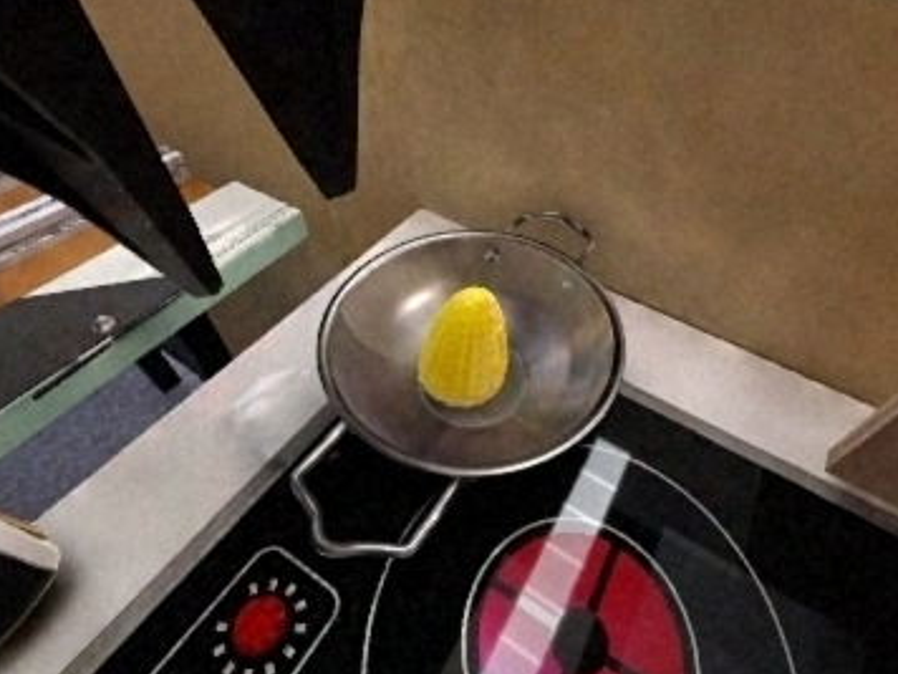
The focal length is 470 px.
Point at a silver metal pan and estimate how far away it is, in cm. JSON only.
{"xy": [546, 291], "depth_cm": 18.4}
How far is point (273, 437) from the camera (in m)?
0.156
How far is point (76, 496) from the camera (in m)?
0.140
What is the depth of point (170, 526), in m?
0.136
